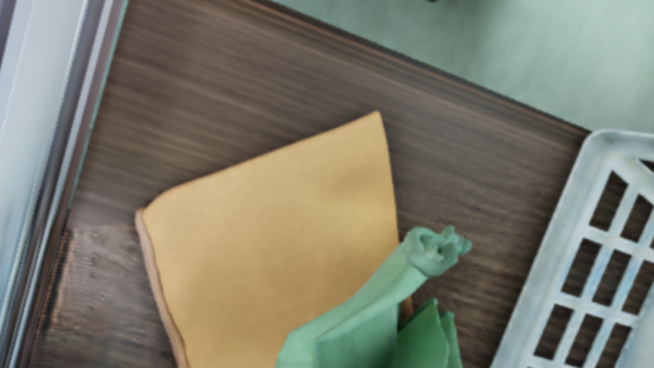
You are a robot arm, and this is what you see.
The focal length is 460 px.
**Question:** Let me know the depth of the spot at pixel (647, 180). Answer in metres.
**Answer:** Somewhere near 0.220m.

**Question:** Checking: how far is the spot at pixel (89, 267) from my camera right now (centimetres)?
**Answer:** About 17.2cm from the camera.

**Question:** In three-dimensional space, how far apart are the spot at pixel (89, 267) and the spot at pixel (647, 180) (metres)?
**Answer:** Approximately 0.238m.

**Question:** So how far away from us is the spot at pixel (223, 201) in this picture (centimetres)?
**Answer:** 17.8cm or so.

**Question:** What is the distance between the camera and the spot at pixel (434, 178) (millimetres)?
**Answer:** Roughly 204mm from the viewpoint.

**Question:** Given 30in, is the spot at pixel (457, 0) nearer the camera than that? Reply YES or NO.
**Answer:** YES.

